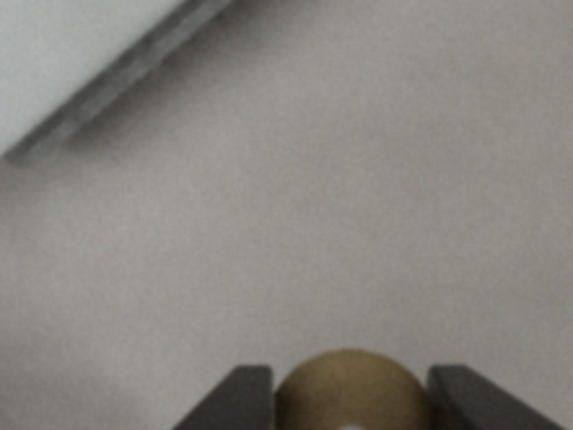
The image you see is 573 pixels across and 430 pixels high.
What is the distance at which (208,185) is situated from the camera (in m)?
0.132

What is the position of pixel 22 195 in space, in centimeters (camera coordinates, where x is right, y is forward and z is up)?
(-3.6, 13.2, 0.3)

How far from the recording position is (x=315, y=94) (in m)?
0.128

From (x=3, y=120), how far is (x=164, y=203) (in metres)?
0.030

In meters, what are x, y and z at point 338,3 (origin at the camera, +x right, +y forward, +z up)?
(0.007, 0.123, 0.028)

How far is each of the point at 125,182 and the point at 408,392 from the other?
2.02 inches

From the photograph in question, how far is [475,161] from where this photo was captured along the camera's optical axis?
132 mm

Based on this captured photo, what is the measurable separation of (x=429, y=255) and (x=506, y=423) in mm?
51

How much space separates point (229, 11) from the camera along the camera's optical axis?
0.404 ft

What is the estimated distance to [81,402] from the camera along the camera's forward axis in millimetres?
144

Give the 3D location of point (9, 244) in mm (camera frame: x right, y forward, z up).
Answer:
(-38, 134, -4)

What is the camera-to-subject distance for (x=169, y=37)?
0.376ft

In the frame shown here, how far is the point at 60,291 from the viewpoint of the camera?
0.450 feet

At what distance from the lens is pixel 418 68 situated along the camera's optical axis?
0.127 m

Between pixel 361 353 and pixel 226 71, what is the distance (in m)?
0.044

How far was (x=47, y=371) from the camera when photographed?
0.142 meters
